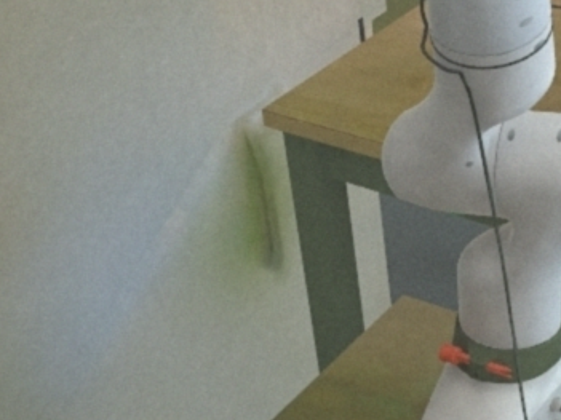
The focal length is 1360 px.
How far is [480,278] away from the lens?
4.604 feet

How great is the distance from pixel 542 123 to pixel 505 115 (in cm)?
8.8

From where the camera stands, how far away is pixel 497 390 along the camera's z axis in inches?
56.61

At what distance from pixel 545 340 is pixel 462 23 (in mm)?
410

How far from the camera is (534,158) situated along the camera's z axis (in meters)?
1.31

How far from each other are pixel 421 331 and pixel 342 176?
323mm

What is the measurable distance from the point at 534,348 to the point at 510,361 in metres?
0.03

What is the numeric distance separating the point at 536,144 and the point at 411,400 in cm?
41.6

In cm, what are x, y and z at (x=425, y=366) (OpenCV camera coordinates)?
(17.7, 19.0, 165.4)

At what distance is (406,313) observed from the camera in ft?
5.74

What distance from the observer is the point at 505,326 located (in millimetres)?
1417

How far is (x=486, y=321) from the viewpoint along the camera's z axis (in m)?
1.42

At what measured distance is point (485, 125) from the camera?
4.164 feet

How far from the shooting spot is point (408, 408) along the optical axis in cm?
159.1

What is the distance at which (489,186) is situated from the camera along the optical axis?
129.6 centimetres

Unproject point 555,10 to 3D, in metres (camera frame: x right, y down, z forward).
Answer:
(0.420, -0.305, 2.087)

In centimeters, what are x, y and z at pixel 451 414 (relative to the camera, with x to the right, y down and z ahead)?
(18.2, 21.8, 144.9)
